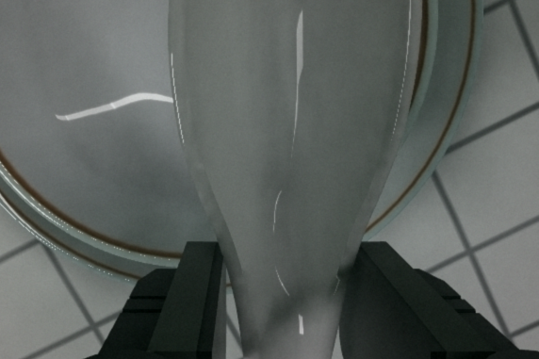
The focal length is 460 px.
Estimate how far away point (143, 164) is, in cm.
14.8
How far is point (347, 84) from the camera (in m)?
0.075
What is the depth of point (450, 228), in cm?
17.4
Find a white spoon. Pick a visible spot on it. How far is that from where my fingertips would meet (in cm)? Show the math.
Where the fingertips would meet: pixel (287, 310), depth ~ 7.8 cm
White spoon: pixel (313, 68), depth ~ 8.0 cm
Forward = object depth - fingertip depth = 8.0 - 7.8 = 0.2 cm
Right of the fingertips ~ 0.5 cm
Down from the fingertips ~ -4.1 cm
Total distance = sqrt(forward**2 + right**2 + down**2) = sqrt(0.2**2 + 0.5**2 + (-4.1)**2) = 4.1 cm
